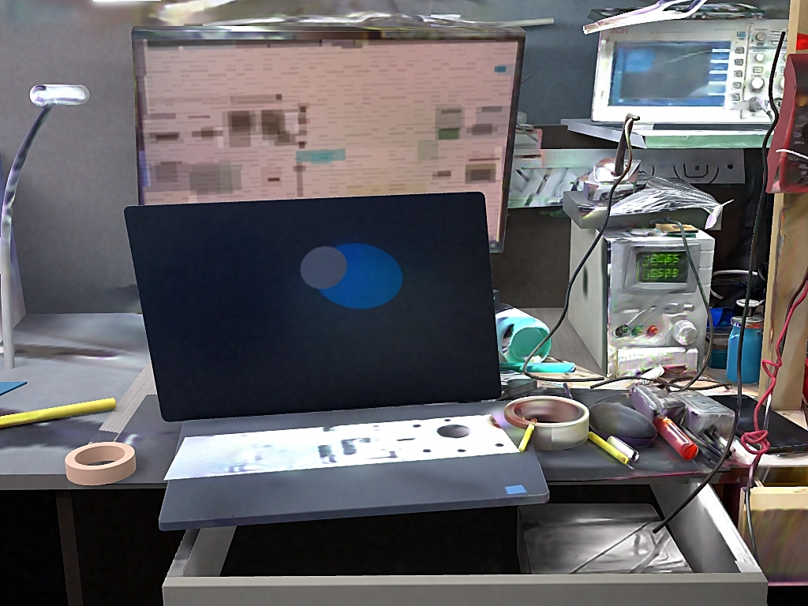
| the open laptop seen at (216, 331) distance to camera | 1.2 m. |
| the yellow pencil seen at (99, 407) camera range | 1.3 m. |
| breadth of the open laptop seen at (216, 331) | 0.4 m. |
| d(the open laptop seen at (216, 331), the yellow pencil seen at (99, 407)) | 0.2 m. |
